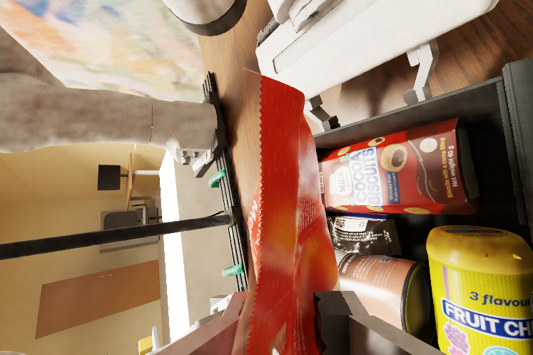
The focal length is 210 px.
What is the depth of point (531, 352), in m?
0.124
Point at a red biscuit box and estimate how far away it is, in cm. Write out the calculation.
Pixel: (372, 184)
Edge pixels: (388, 135), (403, 213)
Size in pixels = sqrt((403 - 388)**2 + (213 - 135)**2) = 79 px
Physical size ~ 7.4 cm
Distance = focal length * physical size / size in pixels = 210 * 7.4 / 79 = 19.7 cm
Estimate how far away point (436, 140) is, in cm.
16.5
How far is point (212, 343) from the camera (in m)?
0.053
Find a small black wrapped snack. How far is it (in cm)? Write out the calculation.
Pixel: (387, 243)
Edge pixels: (363, 255), (365, 219)
Size in pixels = sqrt((365 - 363)**2 + (255 - 219)**2) = 36 px
Physical size ~ 3.5 cm
Distance = focal length * physical size / size in pixels = 210 * 3.5 / 36 = 20.4 cm
